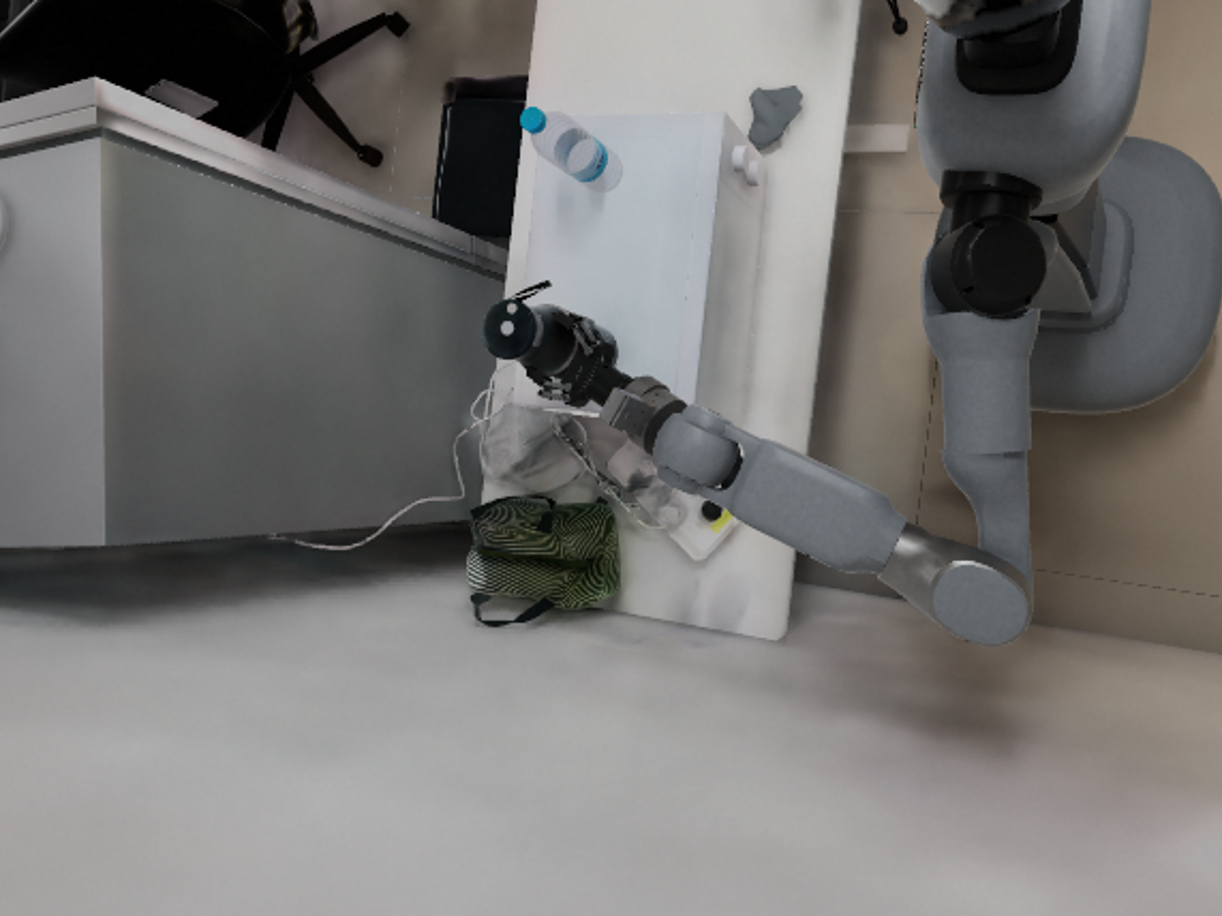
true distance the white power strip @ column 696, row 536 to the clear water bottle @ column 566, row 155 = 66 cm
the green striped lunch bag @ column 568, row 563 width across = 27 cm
